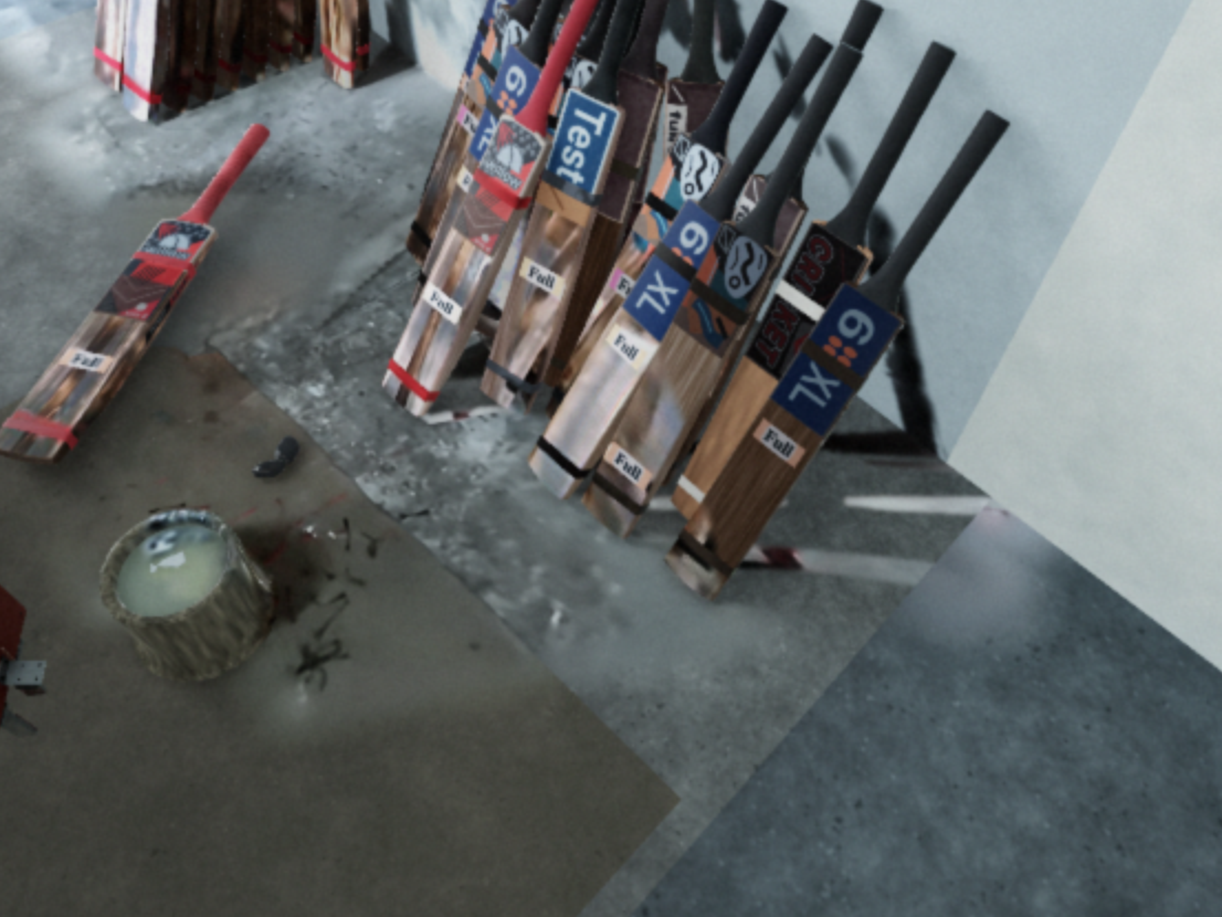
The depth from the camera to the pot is 136 cm.
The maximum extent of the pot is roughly 26 cm.
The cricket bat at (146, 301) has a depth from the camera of 178 cm.
